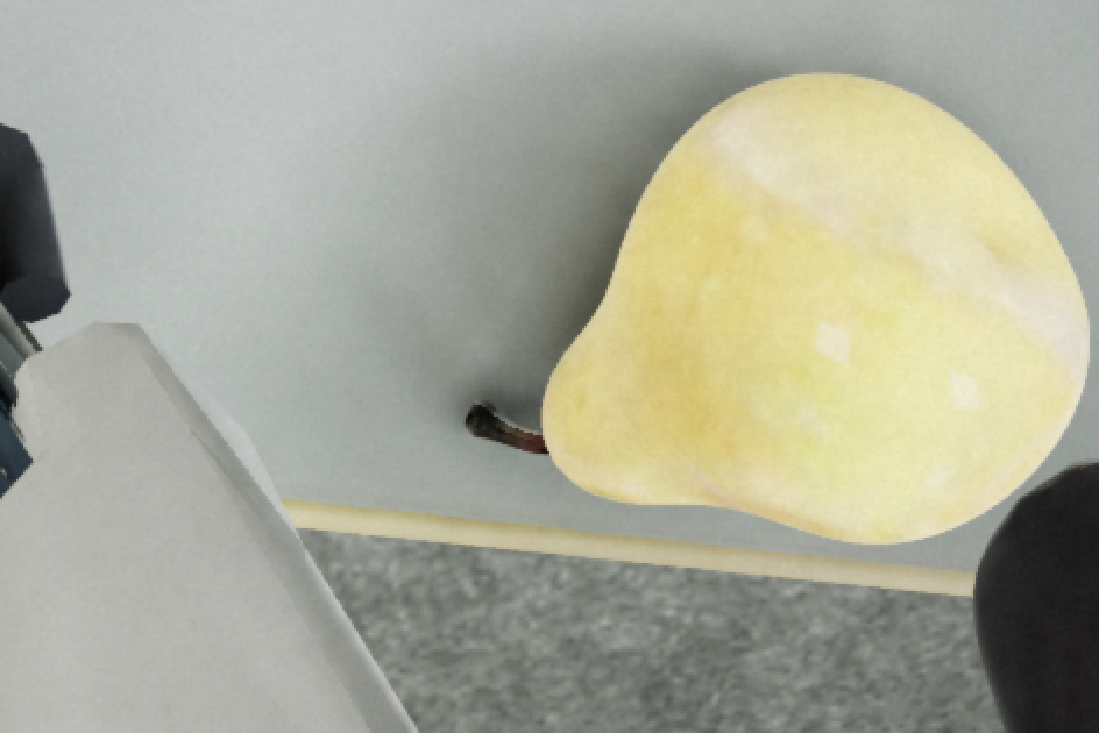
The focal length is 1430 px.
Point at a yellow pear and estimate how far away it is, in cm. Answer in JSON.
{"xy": [832, 266], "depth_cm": 18.1}
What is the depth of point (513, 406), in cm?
26.3
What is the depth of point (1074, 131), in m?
0.242
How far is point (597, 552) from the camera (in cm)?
28.6
